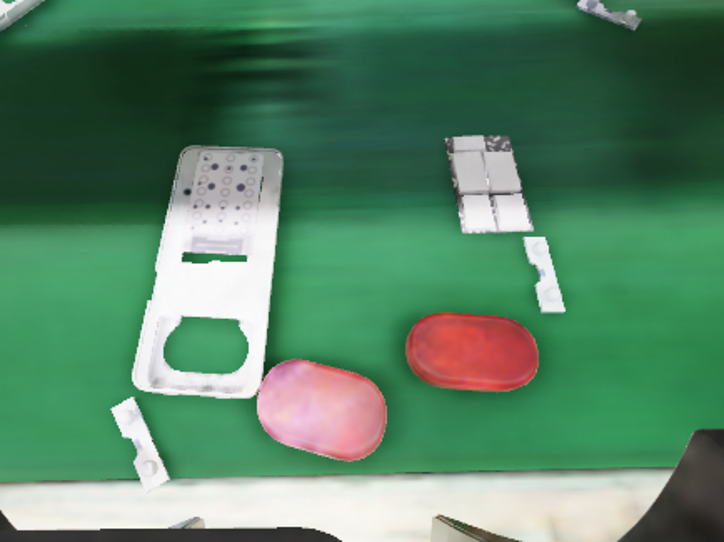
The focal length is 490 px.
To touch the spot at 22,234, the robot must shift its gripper 16.4cm left, 3.8cm up and 15.1cm forward.
